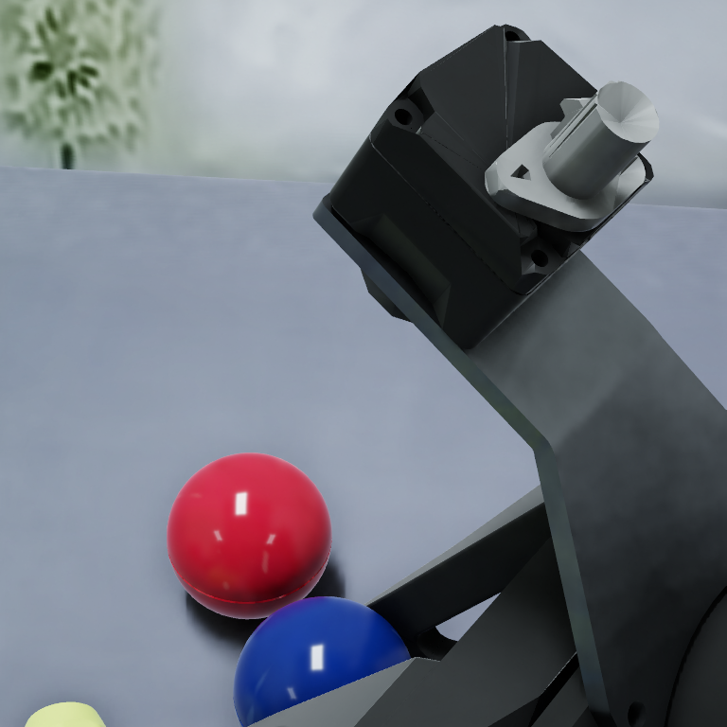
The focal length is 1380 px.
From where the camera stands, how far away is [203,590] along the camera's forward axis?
0.276 metres

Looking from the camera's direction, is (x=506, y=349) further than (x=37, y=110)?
No

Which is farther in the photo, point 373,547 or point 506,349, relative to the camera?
point 373,547

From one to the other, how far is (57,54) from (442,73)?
0.999 feet

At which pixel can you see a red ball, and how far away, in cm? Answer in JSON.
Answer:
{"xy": [246, 558], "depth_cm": 27.1}

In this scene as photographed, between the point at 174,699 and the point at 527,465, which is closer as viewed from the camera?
the point at 174,699

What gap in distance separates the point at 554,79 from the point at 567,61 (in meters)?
0.266

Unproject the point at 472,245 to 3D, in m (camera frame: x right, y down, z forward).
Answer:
(0.012, -0.013, 0.149)

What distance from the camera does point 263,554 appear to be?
0.271 meters

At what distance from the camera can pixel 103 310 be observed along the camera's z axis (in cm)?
36.3

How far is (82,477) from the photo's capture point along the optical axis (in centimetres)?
32.1

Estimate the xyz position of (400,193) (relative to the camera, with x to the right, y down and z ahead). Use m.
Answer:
(0.004, -0.019, 0.151)

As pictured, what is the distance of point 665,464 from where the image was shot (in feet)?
0.564

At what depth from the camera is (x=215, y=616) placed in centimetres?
29.4

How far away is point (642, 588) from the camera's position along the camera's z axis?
16.7cm

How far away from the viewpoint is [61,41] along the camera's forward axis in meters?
0.425

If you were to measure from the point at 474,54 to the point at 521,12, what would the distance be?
26.5 centimetres

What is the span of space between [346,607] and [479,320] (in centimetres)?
11.4
